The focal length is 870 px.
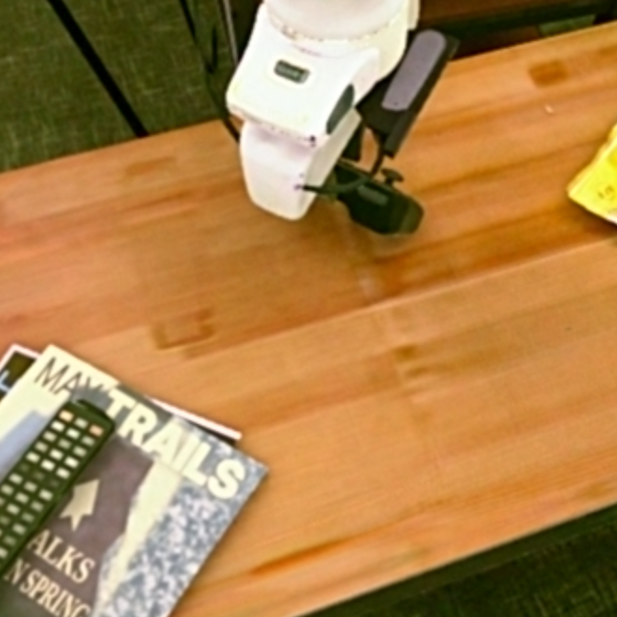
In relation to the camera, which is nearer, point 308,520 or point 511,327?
point 308,520

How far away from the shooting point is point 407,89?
1.807 feet

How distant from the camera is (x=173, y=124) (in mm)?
1402

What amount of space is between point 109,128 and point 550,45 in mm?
781

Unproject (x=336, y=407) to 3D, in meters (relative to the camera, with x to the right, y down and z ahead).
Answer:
(0.024, 0.081, 0.714)

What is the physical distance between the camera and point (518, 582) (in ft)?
3.603

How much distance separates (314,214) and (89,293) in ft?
0.680

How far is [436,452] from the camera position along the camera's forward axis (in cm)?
69.6

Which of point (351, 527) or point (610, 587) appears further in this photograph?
point (610, 587)

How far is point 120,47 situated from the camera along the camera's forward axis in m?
1.469

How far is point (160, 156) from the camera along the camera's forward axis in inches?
32.28

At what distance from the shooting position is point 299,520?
67.9cm

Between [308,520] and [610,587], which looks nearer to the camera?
[308,520]

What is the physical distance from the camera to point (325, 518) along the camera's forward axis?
2.227ft

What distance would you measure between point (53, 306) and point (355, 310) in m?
0.257

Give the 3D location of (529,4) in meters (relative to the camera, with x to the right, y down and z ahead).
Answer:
(0.262, -0.360, 0.994)

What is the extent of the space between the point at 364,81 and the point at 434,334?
0.279m
